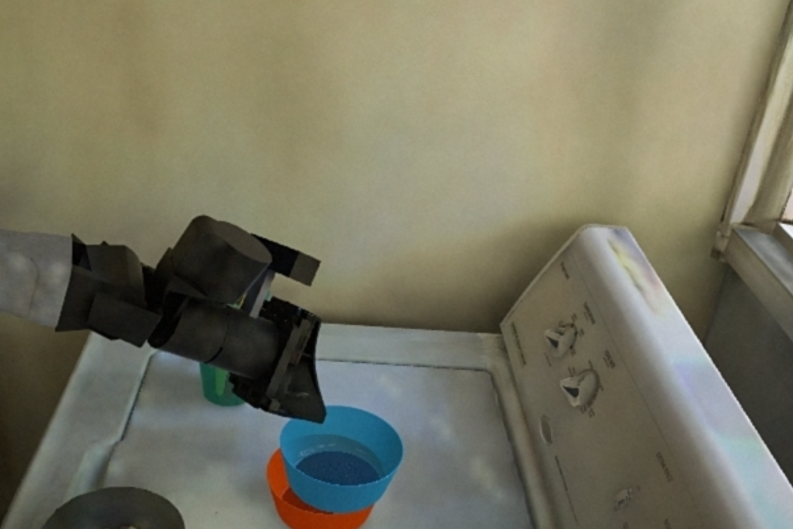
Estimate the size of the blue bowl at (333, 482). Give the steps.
Physical size: about 11.7 cm
Edges: (283, 459), (402, 459)
Size in the image = 402 - 283 = 119 px
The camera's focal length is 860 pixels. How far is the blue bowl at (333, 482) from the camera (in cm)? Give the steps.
Distance from the camera = focal length * physical size / size in the image = 860 * 11.7 / 119 = 84.6 cm
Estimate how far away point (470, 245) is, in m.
1.198
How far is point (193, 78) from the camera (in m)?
1.058
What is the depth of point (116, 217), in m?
1.149
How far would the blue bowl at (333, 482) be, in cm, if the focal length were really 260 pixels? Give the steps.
Distance from the camera = focal length * physical size / size in the image = 260 * 11.7 / 119 = 25.6 cm
